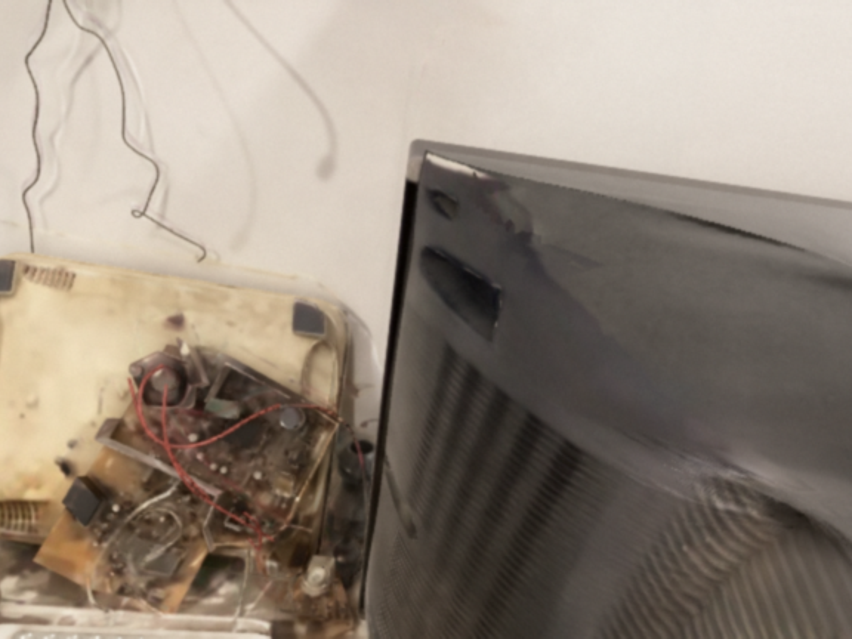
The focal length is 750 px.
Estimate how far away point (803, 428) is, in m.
0.465
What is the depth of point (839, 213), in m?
0.649
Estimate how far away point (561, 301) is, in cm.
51.1
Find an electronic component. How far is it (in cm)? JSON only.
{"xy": [105, 516], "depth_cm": 77.7}
